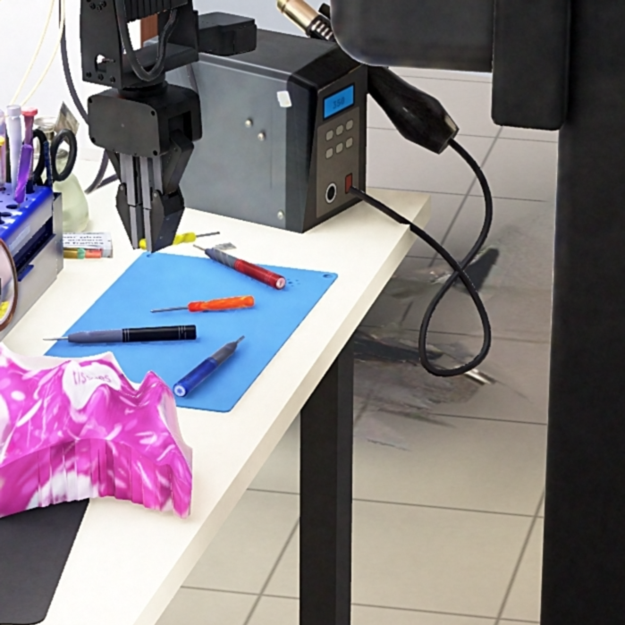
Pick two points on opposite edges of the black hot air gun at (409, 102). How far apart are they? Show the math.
Actual size ≈ 4.2 cm
Edges: (395, 126), (418, 89)
Apparent size = √((418 − 395)² + (126 − 89)²) = 44 px
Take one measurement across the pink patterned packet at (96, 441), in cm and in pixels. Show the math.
Actual size ≈ 11.6 cm
Edges: (96, 354), (96, 496)
Apparent size = 496 − 354 = 142 px
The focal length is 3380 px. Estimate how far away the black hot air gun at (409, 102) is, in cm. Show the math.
Distance from the camera = focal length × actual size / apparent size = 3380 × 4.2 / 44 = 322.6 cm
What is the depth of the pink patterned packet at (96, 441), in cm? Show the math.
Distance from the camera = focal length × actual size / apparent size = 3380 × 11.6 / 142 = 276.1 cm
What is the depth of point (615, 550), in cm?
281.3
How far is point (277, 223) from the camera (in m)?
3.202
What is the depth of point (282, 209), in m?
3.195
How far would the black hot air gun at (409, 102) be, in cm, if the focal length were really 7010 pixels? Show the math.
Distance from the camera = focal length × actual size / apparent size = 7010 × 4.2 / 44 = 669.1 cm
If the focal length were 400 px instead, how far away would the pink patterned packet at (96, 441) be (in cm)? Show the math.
Distance from the camera = focal length × actual size / apparent size = 400 × 11.6 / 142 = 32.7 cm
